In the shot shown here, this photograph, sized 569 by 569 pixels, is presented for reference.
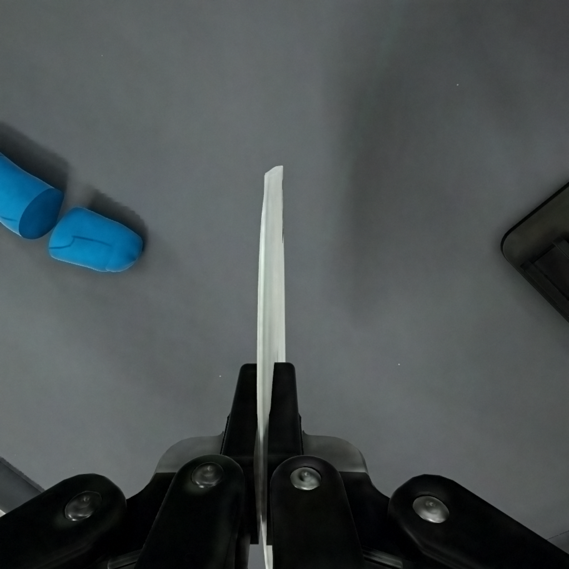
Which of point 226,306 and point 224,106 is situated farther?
point 226,306

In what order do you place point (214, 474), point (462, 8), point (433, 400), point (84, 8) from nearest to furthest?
point (214, 474)
point (462, 8)
point (84, 8)
point (433, 400)

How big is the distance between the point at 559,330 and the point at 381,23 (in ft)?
0.55

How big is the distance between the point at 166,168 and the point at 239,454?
0.17m

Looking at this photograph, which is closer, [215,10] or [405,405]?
[215,10]

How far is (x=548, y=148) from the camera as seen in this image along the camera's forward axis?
0.574 feet

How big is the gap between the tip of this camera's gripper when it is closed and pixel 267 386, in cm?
3.1

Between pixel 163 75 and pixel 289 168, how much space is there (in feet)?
0.24

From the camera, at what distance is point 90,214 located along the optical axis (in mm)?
216

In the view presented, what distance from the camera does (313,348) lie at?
236 mm

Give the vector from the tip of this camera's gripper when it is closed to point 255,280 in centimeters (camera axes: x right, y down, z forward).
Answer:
(-1.2, -3.2, 11.3)

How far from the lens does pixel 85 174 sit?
22.1 cm

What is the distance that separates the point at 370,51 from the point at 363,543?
0.587 ft

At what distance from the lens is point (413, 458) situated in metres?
0.25

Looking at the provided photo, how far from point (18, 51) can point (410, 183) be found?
20.2 centimetres

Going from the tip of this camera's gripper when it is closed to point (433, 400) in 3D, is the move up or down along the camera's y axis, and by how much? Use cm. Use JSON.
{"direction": "down", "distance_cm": 3.6}

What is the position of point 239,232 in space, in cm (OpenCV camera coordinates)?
(-2.4, -2.7, 21.7)

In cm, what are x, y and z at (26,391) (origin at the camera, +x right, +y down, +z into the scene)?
(-18.5, 7.7, 29.6)

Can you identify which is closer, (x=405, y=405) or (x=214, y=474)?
(x=214, y=474)

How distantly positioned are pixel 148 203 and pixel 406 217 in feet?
0.44

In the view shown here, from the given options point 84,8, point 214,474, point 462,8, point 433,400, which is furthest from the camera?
point 433,400

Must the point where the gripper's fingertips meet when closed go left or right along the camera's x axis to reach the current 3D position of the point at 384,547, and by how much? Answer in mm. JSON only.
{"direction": "right", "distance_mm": 19}

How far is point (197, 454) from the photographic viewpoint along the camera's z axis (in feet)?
0.26

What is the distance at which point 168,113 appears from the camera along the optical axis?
7.88 inches

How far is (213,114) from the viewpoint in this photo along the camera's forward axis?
196mm

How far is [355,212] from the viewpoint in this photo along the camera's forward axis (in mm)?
201

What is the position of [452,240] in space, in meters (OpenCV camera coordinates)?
(0.081, -0.021, 0.197)
